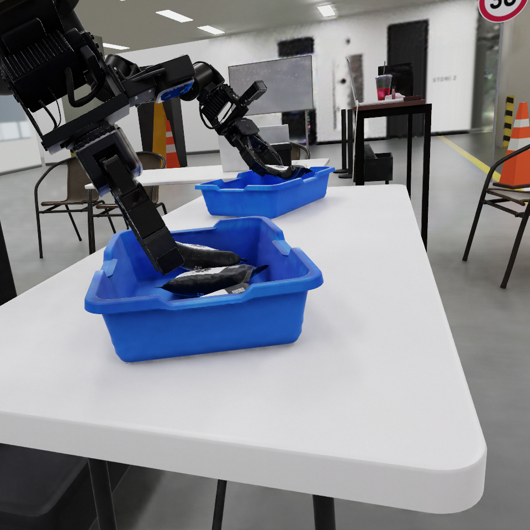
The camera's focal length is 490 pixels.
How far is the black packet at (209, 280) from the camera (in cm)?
67.6
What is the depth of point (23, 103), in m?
0.507
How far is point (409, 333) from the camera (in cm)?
51.3
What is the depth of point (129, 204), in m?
0.458
